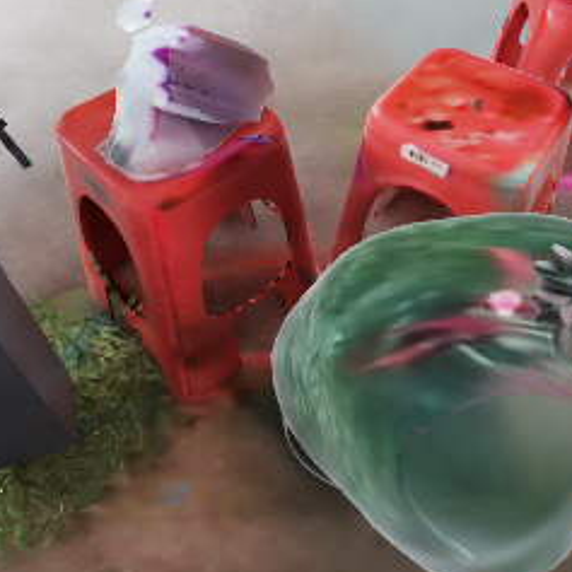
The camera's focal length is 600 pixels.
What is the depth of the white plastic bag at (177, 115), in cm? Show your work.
Real span ≈ 23.4 cm
Edges: (149, 173), (219, 33)
Span in pixels = √((219 - 149)² + (173 - 33)²) = 157 px
Distance = focal length · real span / span in pixels = 600 · 23.4 / 157 = 89.4 cm
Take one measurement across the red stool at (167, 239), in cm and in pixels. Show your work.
Real span ≈ 43.8 cm
Edges: (82, 260), (303, 207)
Span in pixels = √((303 - 82)² + (260 - 207)²) = 227 px
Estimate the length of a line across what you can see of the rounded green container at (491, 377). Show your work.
Real span ≈ 38.5 cm
Edges: (391, 542), (516, 212)
Span in pixels = √((516 - 391)² + (542 - 212)²) = 353 px
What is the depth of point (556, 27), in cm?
125.8
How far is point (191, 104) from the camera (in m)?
0.841
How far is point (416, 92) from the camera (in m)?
1.008
